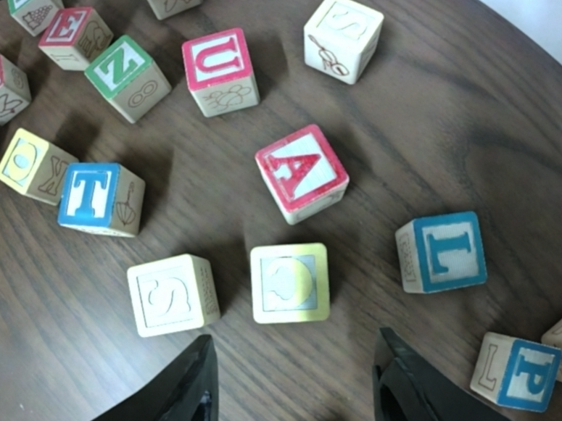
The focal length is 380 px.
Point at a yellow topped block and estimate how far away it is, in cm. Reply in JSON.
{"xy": [295, 273], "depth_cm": 14.6}
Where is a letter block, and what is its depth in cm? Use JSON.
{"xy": [75, 44], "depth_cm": 16.7}
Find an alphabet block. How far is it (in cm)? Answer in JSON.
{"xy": [505, 367], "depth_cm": 13.7}
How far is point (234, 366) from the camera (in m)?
0.176
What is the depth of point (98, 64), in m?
0.163
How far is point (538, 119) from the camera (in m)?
0.172
